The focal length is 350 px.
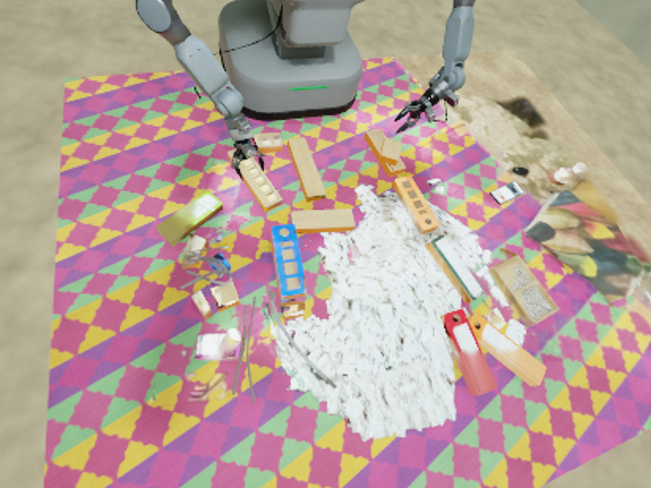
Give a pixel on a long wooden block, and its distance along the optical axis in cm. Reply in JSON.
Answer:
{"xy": [334, 225], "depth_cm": 131.4}

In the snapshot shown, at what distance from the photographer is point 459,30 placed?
3.944 ft

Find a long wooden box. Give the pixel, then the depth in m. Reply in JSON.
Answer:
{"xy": [263, 196], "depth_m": 1.347}

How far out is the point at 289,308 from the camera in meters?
1.150

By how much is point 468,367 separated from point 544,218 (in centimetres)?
76.1

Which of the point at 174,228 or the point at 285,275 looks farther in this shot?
the point at 174,228

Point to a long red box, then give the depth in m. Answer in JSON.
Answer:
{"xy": [477, 378], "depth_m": 1.159}

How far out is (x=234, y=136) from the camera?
123.6cm

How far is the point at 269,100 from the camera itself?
1.350 metres

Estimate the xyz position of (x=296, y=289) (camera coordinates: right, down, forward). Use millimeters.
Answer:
(-90, 137, 1092)

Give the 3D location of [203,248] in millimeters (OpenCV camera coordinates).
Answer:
(-414, 14, 1181)

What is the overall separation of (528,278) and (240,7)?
164.5cm

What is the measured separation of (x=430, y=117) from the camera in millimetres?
1286

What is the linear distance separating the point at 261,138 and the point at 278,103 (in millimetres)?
166

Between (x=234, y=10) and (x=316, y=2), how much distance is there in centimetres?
62.4

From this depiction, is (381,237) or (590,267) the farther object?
(590,267)

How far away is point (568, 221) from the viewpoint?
1.501m

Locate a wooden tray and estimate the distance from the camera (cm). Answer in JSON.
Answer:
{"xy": [498, 270], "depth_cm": 139.7}

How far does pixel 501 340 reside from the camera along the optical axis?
4.044 ft

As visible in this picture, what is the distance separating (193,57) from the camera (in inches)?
40.39
